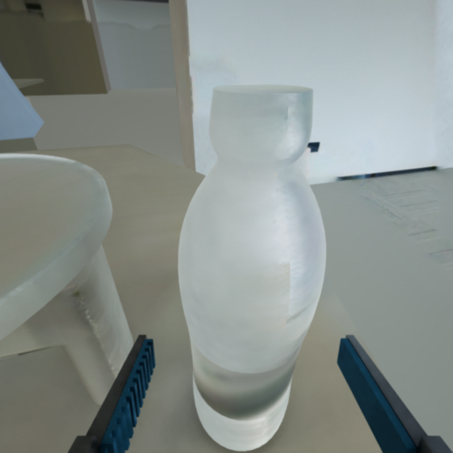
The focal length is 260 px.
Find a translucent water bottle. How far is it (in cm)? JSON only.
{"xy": [233, 222], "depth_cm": 7.9}
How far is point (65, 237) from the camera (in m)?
0.10
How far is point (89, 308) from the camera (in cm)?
14.1
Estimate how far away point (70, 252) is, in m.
0.10
